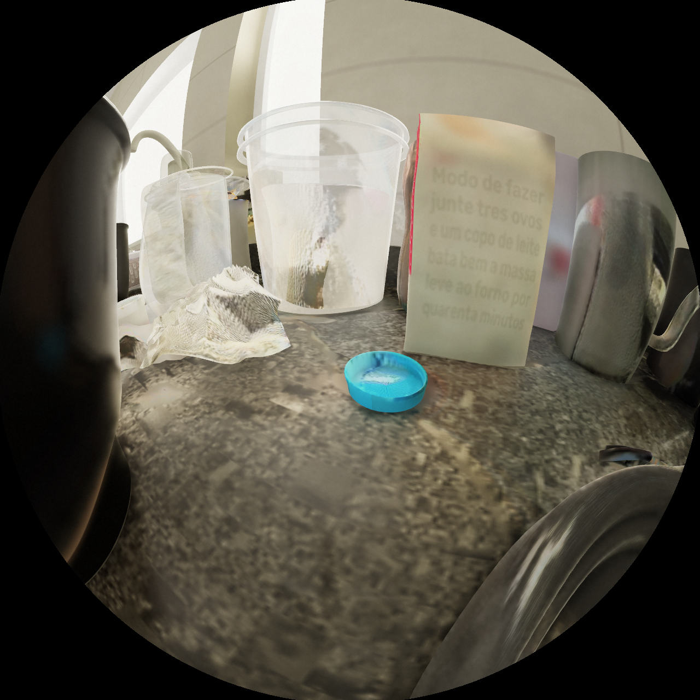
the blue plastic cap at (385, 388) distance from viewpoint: 17.3 cm
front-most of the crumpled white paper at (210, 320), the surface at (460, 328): The crumpled white paper at (210, 320)
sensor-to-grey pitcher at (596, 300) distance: 16.0 cm
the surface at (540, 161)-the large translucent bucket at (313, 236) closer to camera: The surface at (540, 161)
